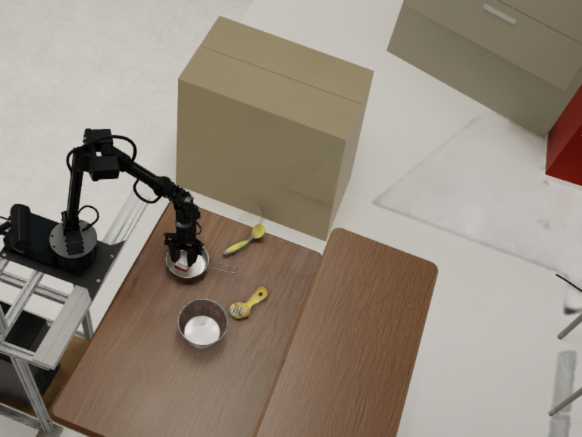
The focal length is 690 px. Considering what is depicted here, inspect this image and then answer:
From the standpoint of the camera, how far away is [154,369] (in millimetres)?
1498

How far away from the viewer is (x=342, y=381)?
1407 mm

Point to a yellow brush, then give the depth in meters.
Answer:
(235, 309), 1.599 meters

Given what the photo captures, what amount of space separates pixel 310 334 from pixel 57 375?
2.801 ft

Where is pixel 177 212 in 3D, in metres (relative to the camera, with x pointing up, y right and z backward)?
(0.013, -0.253, -1.546)

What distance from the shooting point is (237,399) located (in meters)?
1.489

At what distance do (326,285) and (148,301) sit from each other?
413mm

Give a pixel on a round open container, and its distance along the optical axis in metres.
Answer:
[204,325], 1.571 metres

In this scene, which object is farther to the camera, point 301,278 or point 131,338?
point 301,278

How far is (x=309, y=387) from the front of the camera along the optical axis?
138.9 centimetres

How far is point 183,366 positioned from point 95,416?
206 mm

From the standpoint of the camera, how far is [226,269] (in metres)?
1.664

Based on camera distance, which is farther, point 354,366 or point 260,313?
point 260,313

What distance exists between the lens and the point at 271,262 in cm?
169.5

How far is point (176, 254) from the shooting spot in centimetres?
160.6

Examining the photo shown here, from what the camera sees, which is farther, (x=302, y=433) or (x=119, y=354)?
(x=119, y=354)

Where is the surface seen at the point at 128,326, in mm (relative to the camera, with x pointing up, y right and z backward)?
(-241, -363, -1545)

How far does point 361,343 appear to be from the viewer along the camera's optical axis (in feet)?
4.795

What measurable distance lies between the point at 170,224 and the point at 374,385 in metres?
0.643
